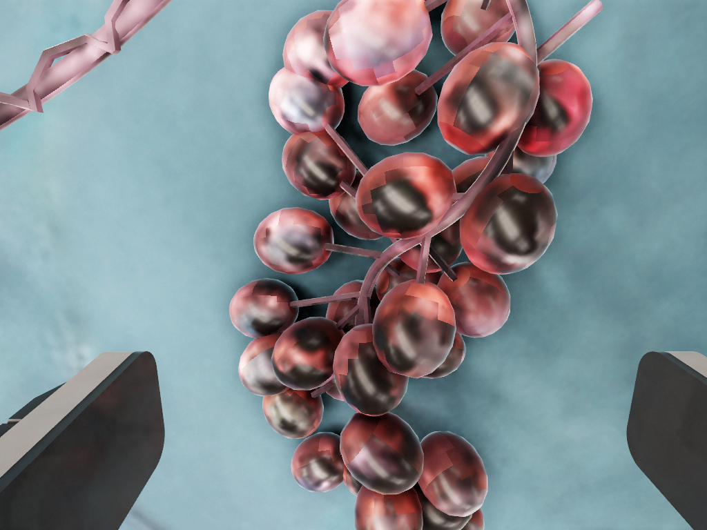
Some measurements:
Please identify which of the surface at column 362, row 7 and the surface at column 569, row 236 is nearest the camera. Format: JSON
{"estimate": "surface at column 362, row 7"}
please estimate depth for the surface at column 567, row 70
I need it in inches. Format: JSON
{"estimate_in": 3.2}
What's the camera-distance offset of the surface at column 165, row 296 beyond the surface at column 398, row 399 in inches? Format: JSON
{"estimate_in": 1.3}
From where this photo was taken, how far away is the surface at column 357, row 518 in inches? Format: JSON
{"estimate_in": 4.0}
